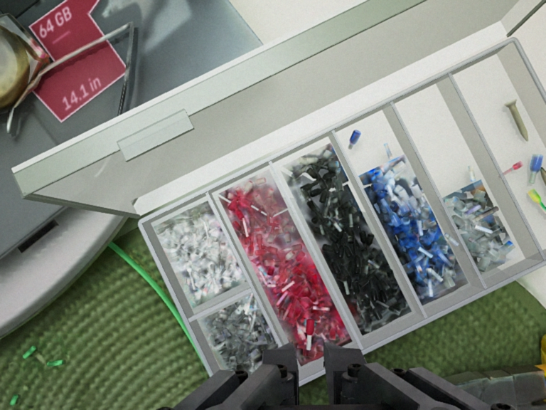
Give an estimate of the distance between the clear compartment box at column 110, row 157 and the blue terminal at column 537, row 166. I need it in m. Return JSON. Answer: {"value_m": 0.219}
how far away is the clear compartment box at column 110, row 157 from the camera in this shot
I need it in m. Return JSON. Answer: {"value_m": 0.174}
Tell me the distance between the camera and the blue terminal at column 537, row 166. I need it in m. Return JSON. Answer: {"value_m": 0.266}
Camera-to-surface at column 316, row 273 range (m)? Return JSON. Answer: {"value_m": 0.262}
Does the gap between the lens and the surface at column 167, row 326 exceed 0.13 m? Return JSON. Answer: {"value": true}
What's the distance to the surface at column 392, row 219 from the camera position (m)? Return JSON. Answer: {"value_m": 0.259}
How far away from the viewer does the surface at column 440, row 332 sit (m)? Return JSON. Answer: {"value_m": 0.271}
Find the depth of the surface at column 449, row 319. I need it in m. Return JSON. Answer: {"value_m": 0.271}
